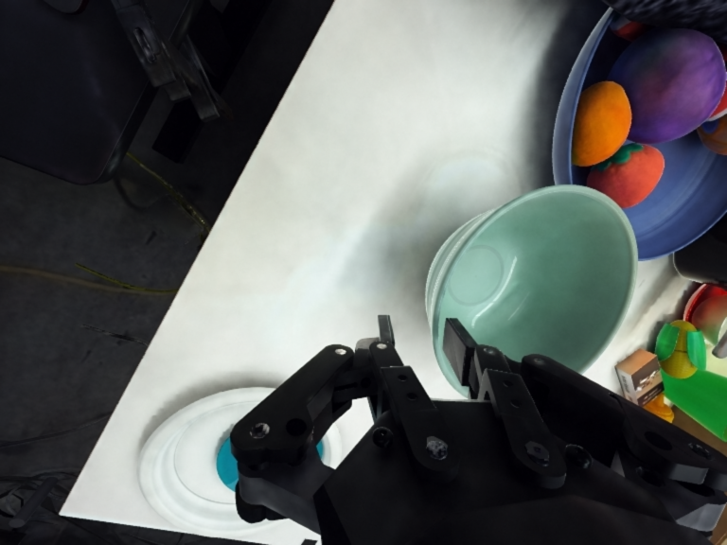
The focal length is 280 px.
Question: Estimate how far from the lens the small toy food box at column 635, row 383 is.
(a) 252 mm
(b) 367 mm
Answer: b

Question: 100 mm: is the purple toy fruit at column 667, row 85 farther than that from the camera?
(a) Yes
(b) No
Answer: a

Question: How big is the depth gap between the orange toy fruit at column 603, row 105 and the spot at pixel column 690, row 503?
(a) 28 mm
(b) 47 mm
(c) 134 mm
(d) 79 mm
Answer: c

Question: What's the distance from my viewpoint to the spot at pixel column 413, row 481?
(a) 35 mm
(b) 66 mm
(c) 18 mm
Answer: b

Question: i need the depth for the spot at pixel column 358, row 475
(a) 39 mm
(b) 68 mm
(c) 118 mm
Answer: b

Question: Give the depth of the toy vegetable at column 683, row 337 relative to the camera.
(a) 1603 mm
(b) 581 mm
(c) 350 mm
(d) 965 mm
Answer: c

Question: How far back from the lens is the spot at pixel column 105, row 476?
(a) 157 mm
(b) 248 mm
Answer: b

Question: Let me know the depth of the spot at pixel column 305, row 518.
(a) 109 mm
(b) 170 mm
(c) 266 mm
(d) 69 mm
Answer: d

